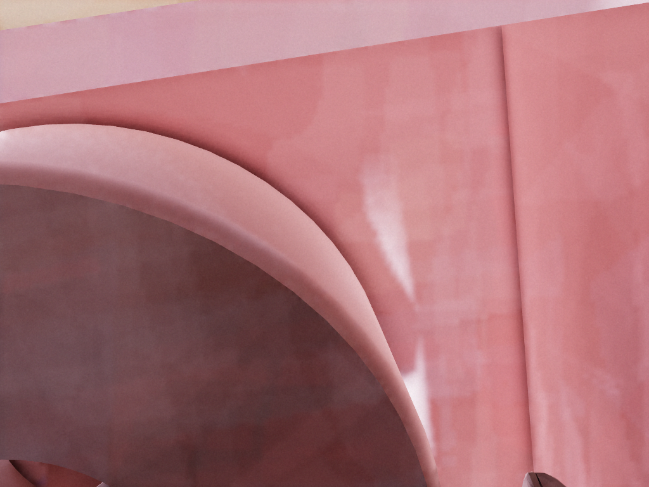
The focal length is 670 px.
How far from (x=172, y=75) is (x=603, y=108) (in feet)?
0.215

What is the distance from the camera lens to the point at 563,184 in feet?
0.327

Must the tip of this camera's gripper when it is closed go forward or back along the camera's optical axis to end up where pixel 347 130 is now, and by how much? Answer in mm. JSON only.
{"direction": "forward", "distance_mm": 21}

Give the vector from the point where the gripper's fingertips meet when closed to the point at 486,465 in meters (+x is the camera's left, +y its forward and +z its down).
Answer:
(-0.032, 0.041, 0.007)

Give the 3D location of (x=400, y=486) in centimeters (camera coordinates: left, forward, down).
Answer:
(-0.9, 8.2, 3.0)

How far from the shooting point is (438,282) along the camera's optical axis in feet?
0.409

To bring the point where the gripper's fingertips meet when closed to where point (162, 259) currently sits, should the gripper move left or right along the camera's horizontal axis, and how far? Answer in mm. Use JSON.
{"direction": "left", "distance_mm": 18}

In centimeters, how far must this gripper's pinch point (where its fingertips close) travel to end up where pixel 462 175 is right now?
6.0

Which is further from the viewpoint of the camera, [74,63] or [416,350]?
[416,350]

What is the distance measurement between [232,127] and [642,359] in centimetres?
7.2

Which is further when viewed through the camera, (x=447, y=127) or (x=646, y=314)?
(x=447, y=127)

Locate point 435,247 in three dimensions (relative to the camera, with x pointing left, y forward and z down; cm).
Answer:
(-2.0, 12.3, 0.1)

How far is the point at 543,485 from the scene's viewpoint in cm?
9.0

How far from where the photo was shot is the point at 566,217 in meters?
0.100

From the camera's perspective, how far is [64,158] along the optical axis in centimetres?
7.6

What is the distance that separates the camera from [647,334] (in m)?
0.083

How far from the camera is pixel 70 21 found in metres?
0.034

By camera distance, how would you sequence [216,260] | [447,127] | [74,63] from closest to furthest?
1. [74,63]
2. [216,260]
3. [447,127]

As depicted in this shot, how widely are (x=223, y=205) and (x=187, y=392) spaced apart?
0.073ft

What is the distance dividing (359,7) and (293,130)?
0.265 ft

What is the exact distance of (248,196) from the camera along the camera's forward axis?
0.093 m

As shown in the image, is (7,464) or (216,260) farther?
(7,464)

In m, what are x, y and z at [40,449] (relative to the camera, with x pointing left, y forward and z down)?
(0.032, 0.077, 0.024)

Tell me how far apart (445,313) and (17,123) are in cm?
8.2

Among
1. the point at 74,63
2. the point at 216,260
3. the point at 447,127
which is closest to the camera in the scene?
the point at 74,63

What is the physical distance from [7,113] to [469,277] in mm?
85

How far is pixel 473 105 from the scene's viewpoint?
0.382 feet
